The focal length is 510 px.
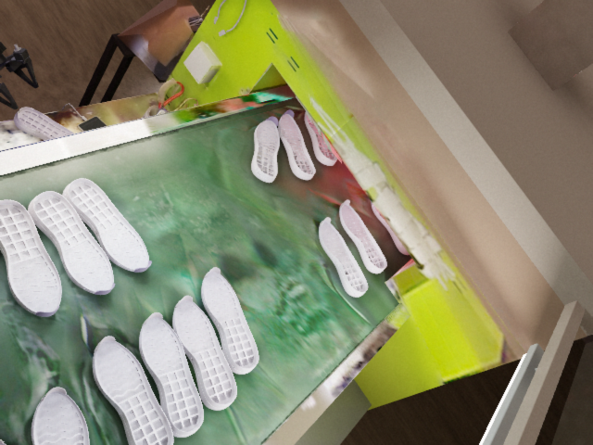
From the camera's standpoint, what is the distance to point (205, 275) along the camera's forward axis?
1097 millimetres

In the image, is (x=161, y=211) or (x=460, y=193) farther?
(x=460, y=193)

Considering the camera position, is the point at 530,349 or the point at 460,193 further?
the point at 460,193

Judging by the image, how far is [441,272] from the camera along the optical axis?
4.396 ft

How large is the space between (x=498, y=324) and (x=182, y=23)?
1247 millimetres

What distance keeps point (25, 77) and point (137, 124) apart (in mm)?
454

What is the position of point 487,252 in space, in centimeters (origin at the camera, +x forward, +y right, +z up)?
(124.6, 46.4, -7.3)

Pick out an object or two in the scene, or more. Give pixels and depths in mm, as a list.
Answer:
- white shoe sole (29, 122): 1402 mm

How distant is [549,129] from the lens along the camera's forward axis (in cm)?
147.9

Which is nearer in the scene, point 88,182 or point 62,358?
point 62,358

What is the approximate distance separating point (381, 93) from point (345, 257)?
17.37 inches

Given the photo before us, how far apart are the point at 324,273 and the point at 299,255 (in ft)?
0.28

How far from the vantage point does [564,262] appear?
114.7 cm

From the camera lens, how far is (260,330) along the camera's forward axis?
1.13 meters

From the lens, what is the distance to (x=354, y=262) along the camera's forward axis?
1.40 m

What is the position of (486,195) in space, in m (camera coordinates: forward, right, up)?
(1.200, 0.445, 0.064)

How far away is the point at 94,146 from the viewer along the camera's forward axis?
3.601 ft

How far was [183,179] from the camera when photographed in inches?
47.61
